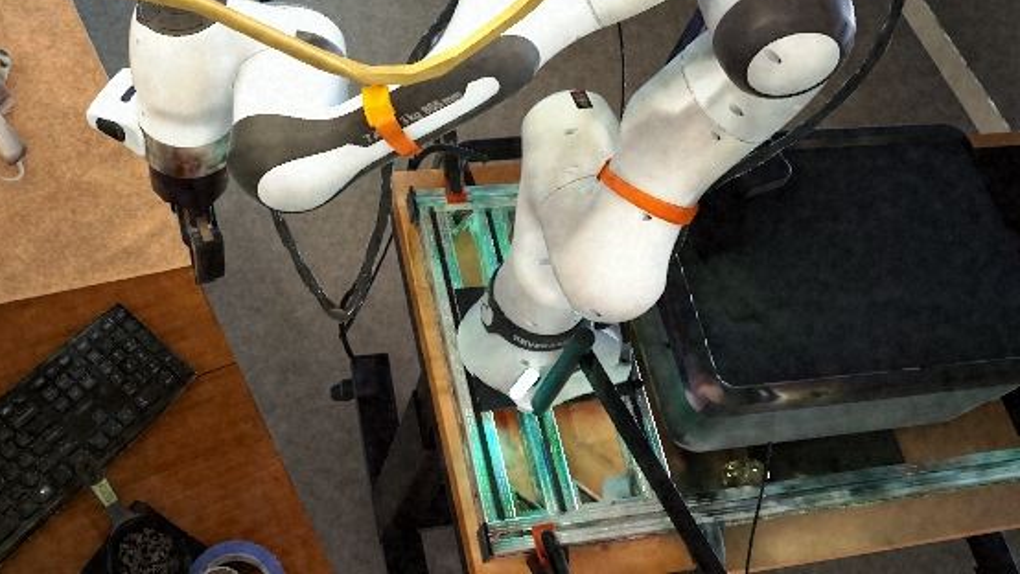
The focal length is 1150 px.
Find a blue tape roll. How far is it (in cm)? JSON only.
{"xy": [271, 565], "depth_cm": 120.5}
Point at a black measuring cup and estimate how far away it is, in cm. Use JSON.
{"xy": [118, 521], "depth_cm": 117.8}
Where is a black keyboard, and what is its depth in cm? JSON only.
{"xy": [67, 414], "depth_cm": 127.9}
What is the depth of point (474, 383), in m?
1.409
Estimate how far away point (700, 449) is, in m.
1.435
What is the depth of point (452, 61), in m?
0.493
